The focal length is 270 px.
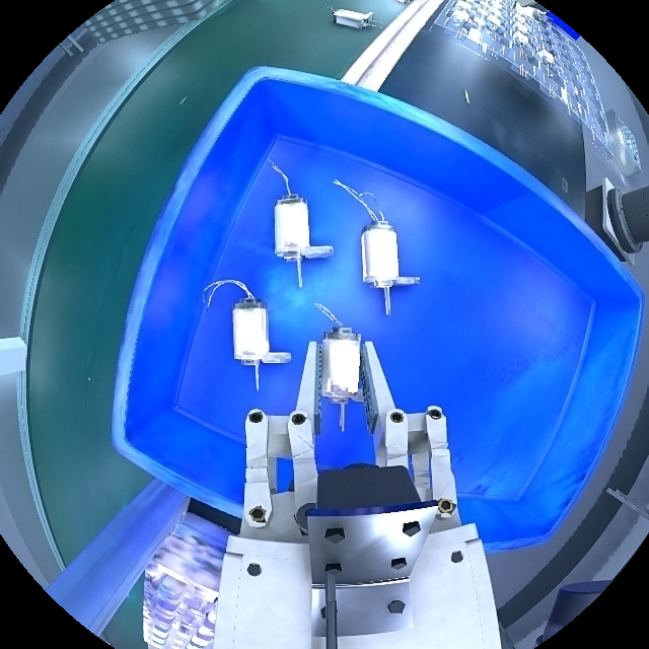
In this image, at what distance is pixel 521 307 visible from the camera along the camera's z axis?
20.7 centimetres

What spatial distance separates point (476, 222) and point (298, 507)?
248 mm

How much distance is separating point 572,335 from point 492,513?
21.6cm

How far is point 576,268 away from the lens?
0.18 m

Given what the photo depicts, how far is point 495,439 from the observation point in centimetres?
21.4

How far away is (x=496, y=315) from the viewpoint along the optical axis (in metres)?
0.21

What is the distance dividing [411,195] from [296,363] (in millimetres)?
170

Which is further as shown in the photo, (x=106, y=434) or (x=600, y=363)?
(x=106, y=434)

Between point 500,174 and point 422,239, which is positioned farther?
point 422,239

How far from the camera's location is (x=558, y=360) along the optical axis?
0.21 meters

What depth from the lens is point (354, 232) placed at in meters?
0.20

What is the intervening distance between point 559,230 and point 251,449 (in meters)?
0.26

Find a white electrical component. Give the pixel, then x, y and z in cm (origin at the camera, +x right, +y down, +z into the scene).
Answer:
[341, 373], at (1.0, 3.1, 16.5)

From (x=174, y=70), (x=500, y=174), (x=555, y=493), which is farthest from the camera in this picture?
(x=174, y=70)

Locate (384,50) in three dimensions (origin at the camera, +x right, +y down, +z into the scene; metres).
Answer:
(0.074, -0.336, 0.195)

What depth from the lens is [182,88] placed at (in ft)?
0.67

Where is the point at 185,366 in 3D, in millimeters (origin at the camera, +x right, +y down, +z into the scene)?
(-120, 36, 205)

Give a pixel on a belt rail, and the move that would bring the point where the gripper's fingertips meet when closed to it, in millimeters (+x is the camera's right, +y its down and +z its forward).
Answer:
[387,40], offset (71, -383, 25)

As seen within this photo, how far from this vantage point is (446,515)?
6.8 centimetres
